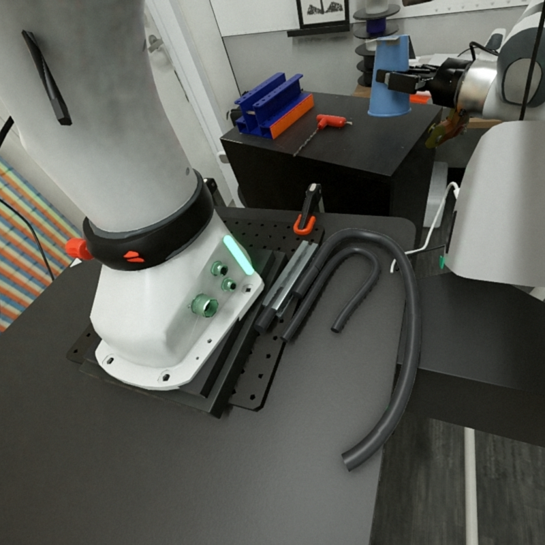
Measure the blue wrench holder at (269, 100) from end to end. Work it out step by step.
Actual span ≈ 20.6 cm
Edges: (239, 130), (300, 88)
Apparent span = sqrt((300 - 239)^2 + (130 - 88)^2) = 74 px
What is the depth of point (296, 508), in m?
0.293
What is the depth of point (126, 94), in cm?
21.2
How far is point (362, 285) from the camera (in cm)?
42.9
